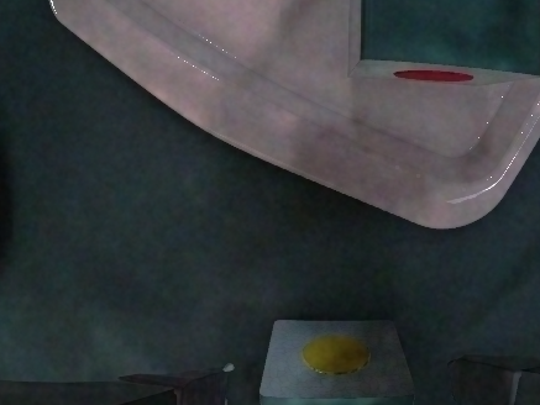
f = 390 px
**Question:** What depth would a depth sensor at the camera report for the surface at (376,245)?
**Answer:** I'd estimate 11.0 cm.

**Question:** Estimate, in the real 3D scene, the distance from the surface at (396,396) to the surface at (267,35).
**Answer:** Just about 9.6 cm.

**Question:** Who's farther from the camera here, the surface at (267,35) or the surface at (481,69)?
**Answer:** The farther one is the surface at (267,35).

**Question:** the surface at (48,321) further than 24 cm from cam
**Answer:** Nope

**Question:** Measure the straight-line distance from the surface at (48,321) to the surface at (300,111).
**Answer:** I get 12.4 cm.

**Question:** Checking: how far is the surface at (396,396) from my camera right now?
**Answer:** Roughly 8.0 cm.

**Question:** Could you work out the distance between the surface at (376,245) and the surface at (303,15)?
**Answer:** Roughly 6.7 cm in a straight line.

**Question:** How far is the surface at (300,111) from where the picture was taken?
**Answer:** It's 9.5 cm away.

